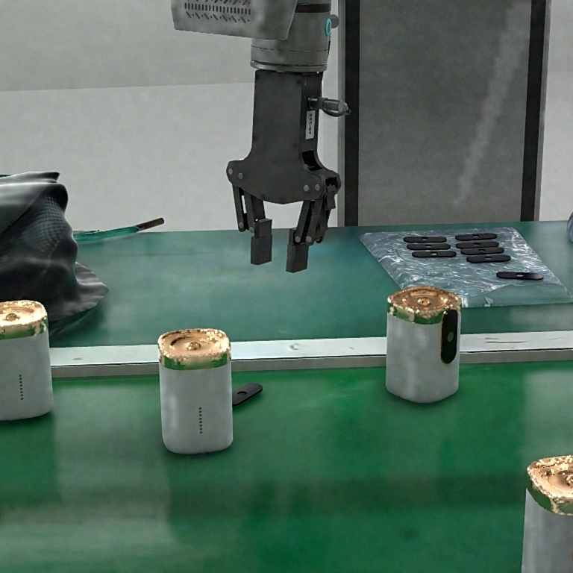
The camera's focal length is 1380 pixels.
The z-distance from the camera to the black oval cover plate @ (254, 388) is 104.7 cm.
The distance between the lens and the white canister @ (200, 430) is 94.7 cm.
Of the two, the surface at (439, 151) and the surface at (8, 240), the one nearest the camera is the surface at (8, 240).
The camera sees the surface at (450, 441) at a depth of 97.0 cm.
